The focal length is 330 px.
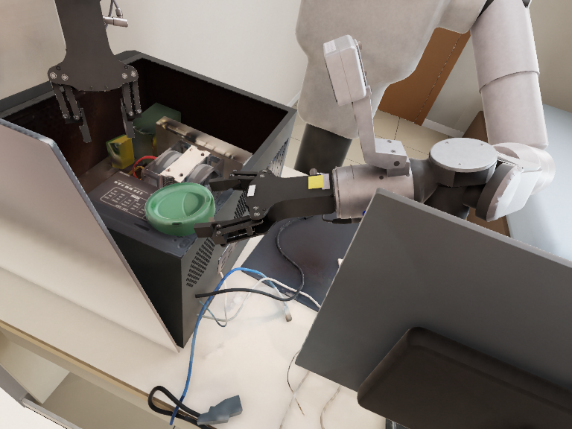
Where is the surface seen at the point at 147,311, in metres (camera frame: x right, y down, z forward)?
(-0.151, 0.106, 0.361)

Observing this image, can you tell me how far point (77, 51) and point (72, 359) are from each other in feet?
1.306

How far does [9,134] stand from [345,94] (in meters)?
0.223

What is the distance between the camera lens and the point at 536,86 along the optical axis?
0.550 metres

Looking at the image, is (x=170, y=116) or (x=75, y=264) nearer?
(x=75, y=264)

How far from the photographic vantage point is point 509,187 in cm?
31.3

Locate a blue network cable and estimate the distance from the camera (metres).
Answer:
(183, 396), 0.438 metres

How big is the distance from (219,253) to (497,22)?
1.966 feet

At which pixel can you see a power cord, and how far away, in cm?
[212,415], 42.9 cm

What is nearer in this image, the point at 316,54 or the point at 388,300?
the point at 388,300

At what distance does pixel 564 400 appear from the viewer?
0.303 m

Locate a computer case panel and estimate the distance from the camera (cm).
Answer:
(71, 227), 24.5 cm

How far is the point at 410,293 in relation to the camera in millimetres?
312

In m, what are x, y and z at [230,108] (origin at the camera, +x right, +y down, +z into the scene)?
(-0.113, -0.217, 0.676)

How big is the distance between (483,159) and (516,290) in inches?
4.66

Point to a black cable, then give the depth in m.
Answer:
(260, 293), 0.508 m

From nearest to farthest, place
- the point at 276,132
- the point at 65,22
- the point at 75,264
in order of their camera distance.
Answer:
the point at 75,264, the point at 65,22, the point at 276,132

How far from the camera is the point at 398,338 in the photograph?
35.7cm

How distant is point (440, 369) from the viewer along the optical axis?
32.5 cm

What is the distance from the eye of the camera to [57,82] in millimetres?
356

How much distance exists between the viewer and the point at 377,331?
36.1 cm
